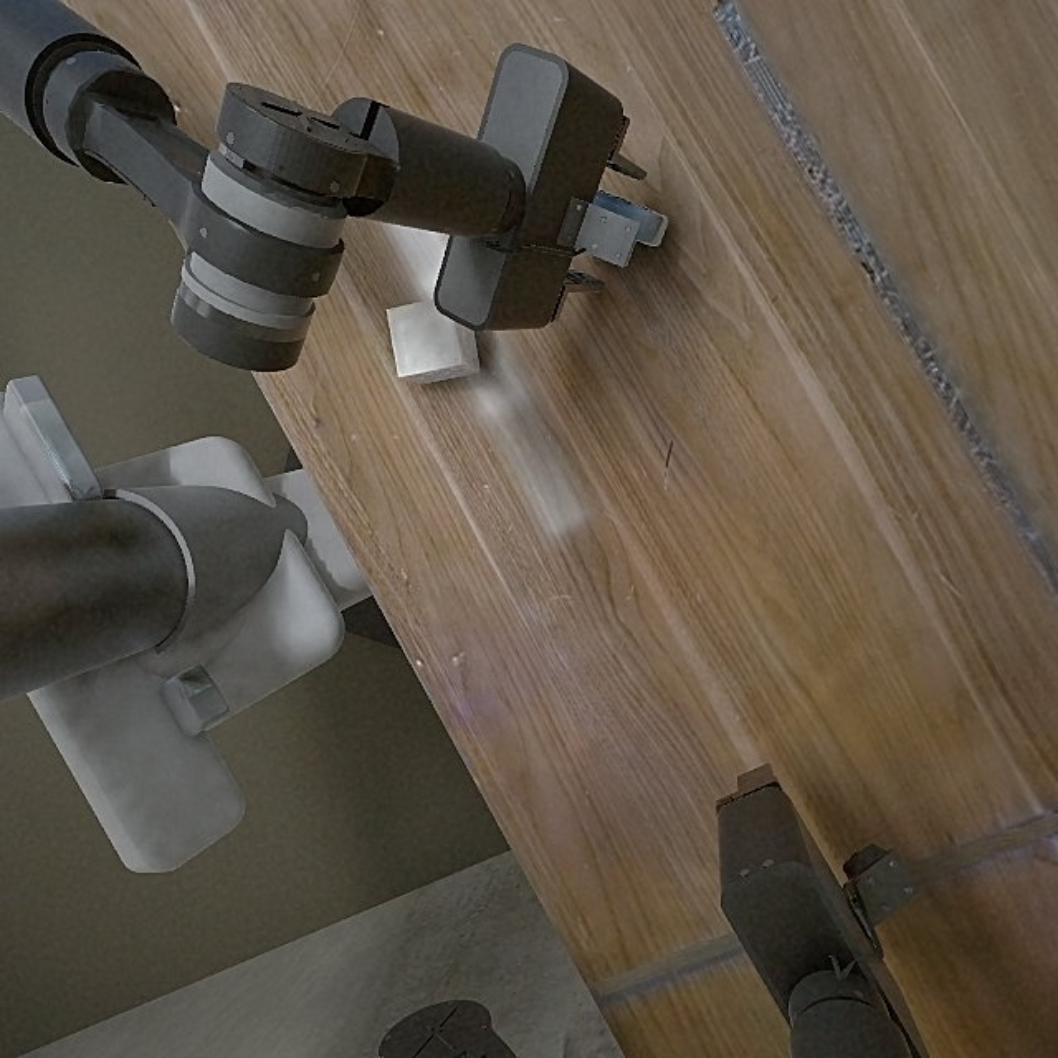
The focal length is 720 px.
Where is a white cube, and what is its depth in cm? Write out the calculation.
Position in the image: (419, 341)
Endpoints: (426, 300), (440, 379)
Size in the image = √((440 - 426)² + (379 - 300)²) = 80 px
Real size ≈ 6.6 cm
Distance = focal length × real size / size in the image = 720 × 6.6 / 80 = 59.4 cm
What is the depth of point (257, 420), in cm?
158.2
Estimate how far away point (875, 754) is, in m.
0.560
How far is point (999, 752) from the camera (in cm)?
54.2
